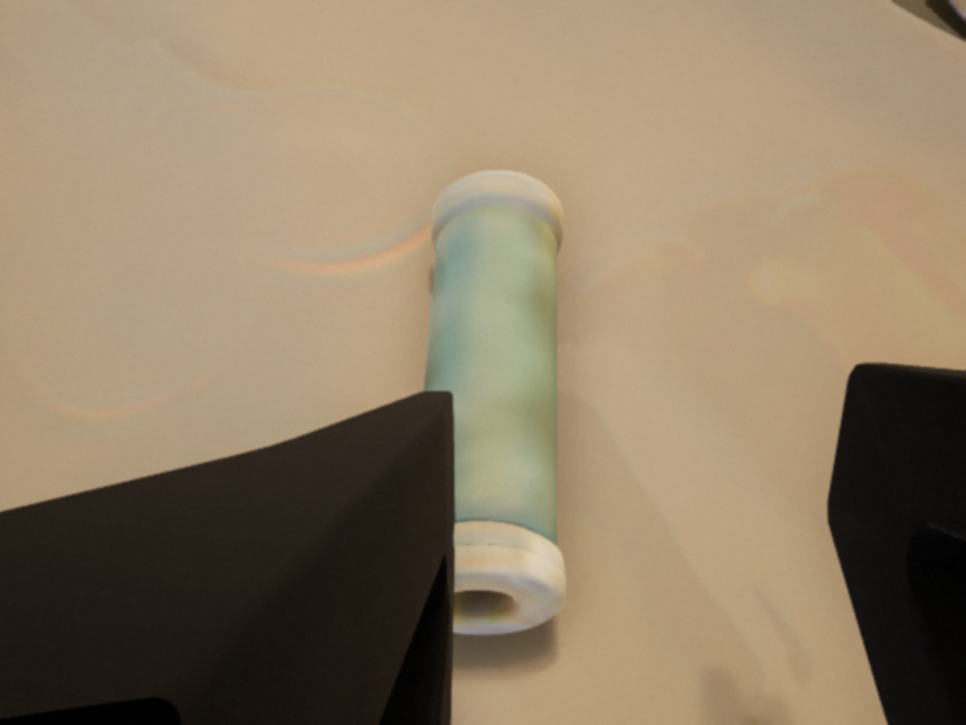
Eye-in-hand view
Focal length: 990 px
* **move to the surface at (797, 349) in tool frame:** 3.0 centimeters right, 1.4 centimeters down, 5.3 centimeters forward
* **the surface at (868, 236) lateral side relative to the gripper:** right
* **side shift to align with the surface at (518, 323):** 0.9 centimeters left
